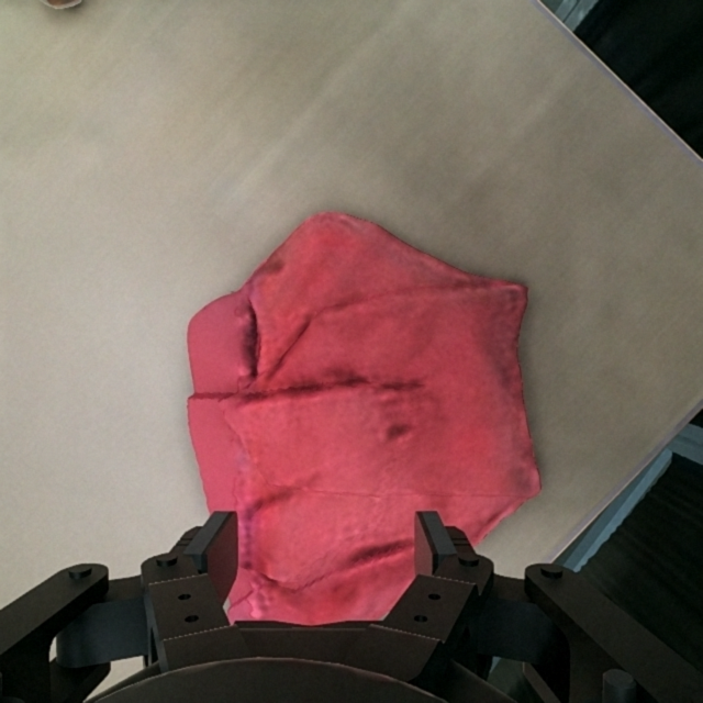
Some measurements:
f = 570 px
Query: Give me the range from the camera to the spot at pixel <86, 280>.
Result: The estimated depth of the spot at pixel <86, 280> from the camera is 30.9 cm.
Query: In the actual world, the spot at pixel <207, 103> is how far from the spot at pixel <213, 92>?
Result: The 3D distance between the spot at pixel <207, 103> and the spot at pixel <213, 92> comes to 0.7 cm.
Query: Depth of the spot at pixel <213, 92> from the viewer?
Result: The z-distance from the camera to the spot at pixel <213, 92> is 30.3 cm.
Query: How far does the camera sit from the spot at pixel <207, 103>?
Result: The camera sees the spot at pixel <207, 103> at a depth of 30.4 cm.
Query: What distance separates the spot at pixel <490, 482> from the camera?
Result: From the viewpoint of this photo, the spot at pixel <490, 482> is 29.1 cm away.
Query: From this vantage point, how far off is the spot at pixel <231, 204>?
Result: The camera is separated from the spot at pixel <231, 204> by 30.6 cm.
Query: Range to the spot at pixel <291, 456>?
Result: The spot at pixel <291, 456> has a depth from the camera of 27.9 cm.
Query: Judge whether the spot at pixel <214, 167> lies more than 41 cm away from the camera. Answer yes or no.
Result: no
